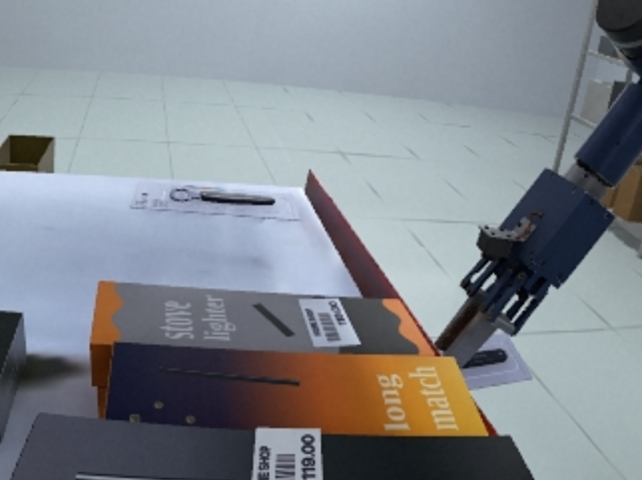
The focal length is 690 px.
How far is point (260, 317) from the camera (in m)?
0.37
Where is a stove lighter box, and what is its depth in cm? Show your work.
Location: (278, 321)
Opposite edges: (91, 333), (420, 333)
Size in pixels = 420 - 91 = 329 px
True size ≈ 17.7 cm
Depth = focal length * true size / size in pixels = 690 * 17.7 / 329 = 37.1 cm
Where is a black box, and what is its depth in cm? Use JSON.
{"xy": [172, 475], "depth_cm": 22.7}
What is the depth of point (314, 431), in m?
0.27
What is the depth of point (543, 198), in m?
0.60
